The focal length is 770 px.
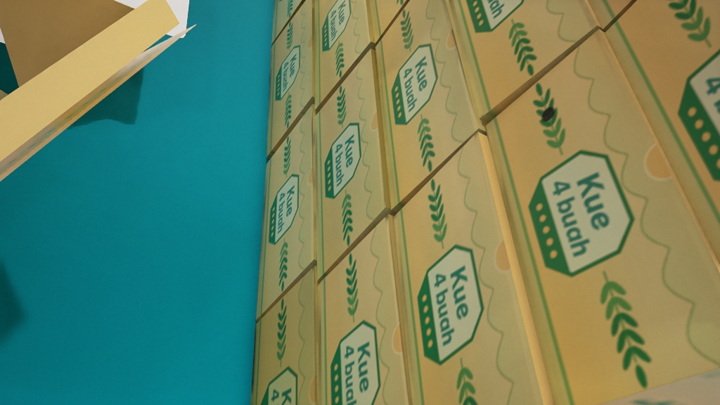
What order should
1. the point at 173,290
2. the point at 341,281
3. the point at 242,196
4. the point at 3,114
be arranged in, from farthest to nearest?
the point at 242,196, the point at 173,290, the point at 341,281, the point at 3,114

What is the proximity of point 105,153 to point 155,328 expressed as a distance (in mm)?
127

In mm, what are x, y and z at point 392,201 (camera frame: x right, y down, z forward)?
(17, -1, 394)

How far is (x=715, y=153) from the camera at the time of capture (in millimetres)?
252

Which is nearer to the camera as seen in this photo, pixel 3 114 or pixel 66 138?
pixel 3 114

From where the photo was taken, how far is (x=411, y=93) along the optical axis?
1.382 feet

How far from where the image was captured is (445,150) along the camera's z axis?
1.213 ft

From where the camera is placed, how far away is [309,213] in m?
0.467

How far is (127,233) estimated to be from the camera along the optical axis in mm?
462

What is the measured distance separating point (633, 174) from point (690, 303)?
0.184 feet

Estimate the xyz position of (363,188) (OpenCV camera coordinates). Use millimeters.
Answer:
(2, -7, 421)

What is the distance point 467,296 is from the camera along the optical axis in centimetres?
31.2

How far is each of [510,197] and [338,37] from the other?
0.263 m

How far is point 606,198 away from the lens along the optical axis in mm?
280

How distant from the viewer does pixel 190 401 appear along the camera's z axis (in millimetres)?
416

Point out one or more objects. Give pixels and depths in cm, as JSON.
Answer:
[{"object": "yellow box", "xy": [363, 335], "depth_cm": 36.6}]

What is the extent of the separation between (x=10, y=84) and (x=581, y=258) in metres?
0.374

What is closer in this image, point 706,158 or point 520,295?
point 706,158
